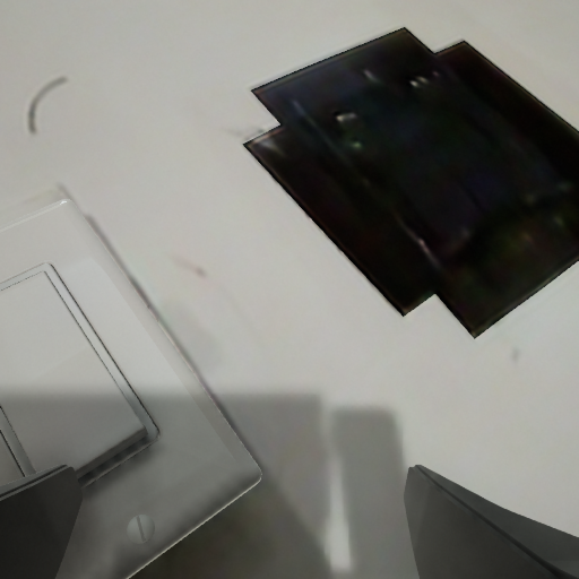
The estimated depth of pixel [248, 210] from the camera is 9.1 inches.
In camera coordinates, pixel [58, 247] has a depth of 7.0 inches.
Measured point to point, pixel [225, 560] and pixel [248, 210] are 5.0 inches apart.
